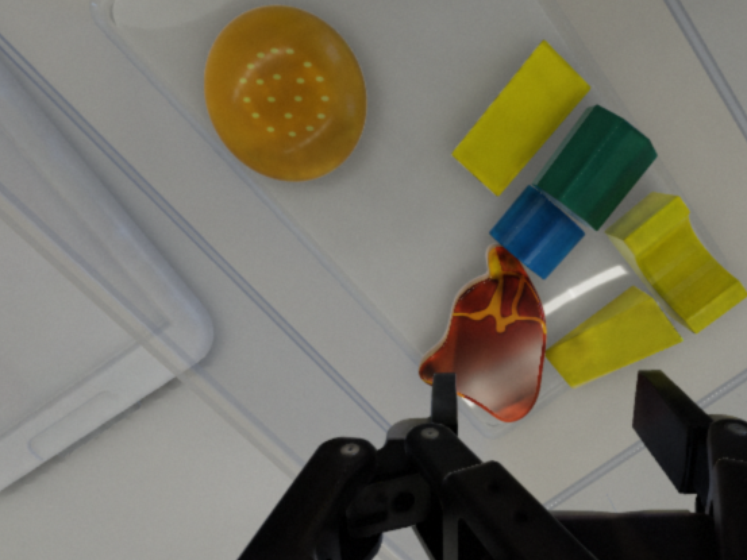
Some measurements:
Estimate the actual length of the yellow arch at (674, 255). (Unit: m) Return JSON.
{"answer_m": 0.065}

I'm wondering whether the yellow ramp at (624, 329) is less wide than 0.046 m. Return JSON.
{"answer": true}

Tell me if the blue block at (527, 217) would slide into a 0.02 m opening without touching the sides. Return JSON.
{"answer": false}

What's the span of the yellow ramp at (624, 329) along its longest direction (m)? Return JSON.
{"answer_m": 0.063}

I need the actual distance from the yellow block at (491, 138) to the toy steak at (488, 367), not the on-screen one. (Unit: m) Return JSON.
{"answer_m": 0.110}

